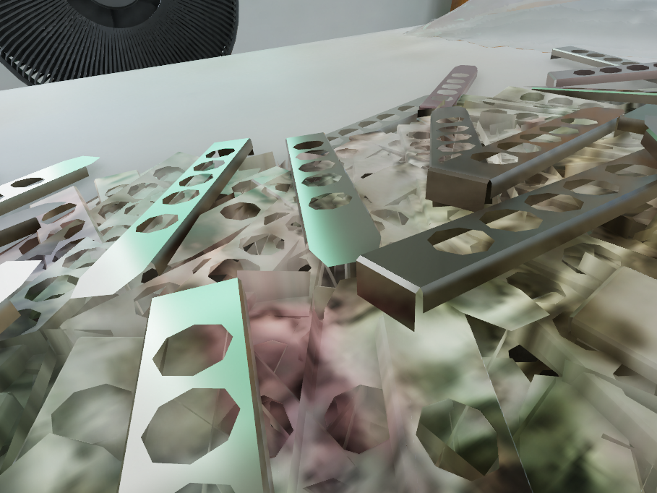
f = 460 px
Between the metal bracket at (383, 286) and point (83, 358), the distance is 5.5 centimeters.
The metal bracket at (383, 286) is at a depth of 7.9 centimeters.
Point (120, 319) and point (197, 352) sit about 2.4 centimeters from each other.
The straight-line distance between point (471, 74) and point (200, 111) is 17.6 centimeters.
